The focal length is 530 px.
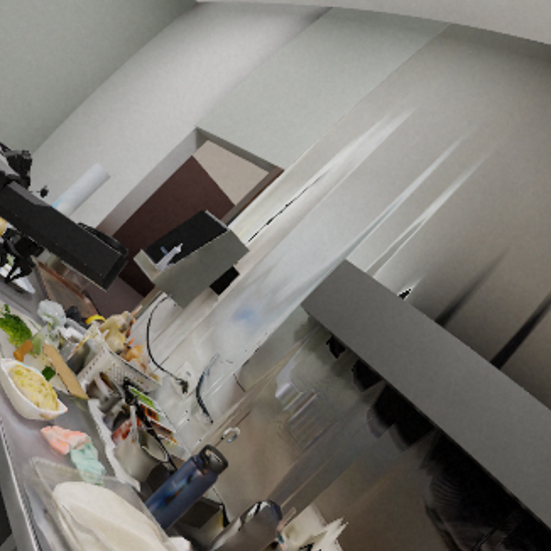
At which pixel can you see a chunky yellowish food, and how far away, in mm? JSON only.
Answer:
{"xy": [29, 379], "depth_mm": 1029}

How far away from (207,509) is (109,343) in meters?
0.554

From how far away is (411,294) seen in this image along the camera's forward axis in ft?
4.464

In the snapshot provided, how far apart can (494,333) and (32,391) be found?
1.043 meters

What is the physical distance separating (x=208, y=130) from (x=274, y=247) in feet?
3.105

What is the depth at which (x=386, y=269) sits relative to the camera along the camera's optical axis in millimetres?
1449

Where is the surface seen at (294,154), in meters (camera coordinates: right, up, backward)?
(0.072, 0.453, -1.963)

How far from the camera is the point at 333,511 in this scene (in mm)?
1119

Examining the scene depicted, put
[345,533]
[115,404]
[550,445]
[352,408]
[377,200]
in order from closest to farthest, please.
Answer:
[550,445] → [345,533] → [352,408] → [115,404] → [377,200]

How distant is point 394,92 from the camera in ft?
6.256

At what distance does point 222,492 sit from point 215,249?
0.709 m

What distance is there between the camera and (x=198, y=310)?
1.733 meters

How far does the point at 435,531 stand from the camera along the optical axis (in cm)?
98.3

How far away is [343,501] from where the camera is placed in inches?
44.20

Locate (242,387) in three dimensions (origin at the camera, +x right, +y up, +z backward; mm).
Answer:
(-92, -312, -1457)

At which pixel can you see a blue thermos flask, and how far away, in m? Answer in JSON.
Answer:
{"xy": [186, 492], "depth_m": 1.070}

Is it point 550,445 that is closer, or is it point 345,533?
point 550,445

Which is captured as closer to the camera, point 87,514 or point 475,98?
point 87,514

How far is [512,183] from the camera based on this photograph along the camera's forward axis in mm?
1404
